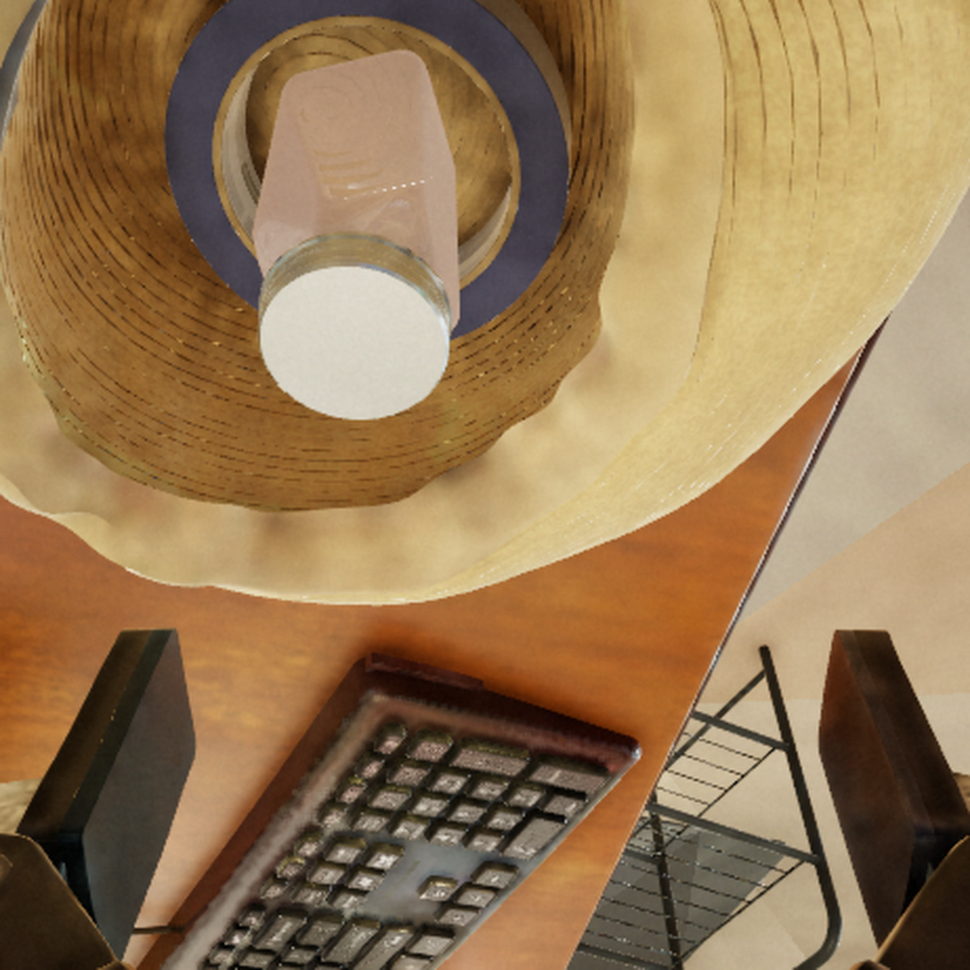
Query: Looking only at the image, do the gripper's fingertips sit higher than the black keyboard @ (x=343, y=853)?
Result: Yes.
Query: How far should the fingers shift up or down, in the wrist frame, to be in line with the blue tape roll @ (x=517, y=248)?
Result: 0.001 m up in the wrist view.
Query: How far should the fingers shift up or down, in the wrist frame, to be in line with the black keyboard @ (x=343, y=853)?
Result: 0.303 m down in the wrist view.
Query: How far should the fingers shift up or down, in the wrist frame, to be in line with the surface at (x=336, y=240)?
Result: 0.025 m up in the wrist view.
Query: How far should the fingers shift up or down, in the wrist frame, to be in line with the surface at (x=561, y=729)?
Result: 0.237 m down in the wrist view.
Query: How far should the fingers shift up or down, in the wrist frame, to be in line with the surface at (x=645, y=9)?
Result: 0.070 m up in the wrist view.
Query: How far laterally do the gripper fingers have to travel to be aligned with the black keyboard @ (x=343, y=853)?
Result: Just about 0.079 m to the left.
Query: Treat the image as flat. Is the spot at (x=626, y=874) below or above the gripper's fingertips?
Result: In the image, the spot at (x=626, y=874) is below the gripper's fingertips.
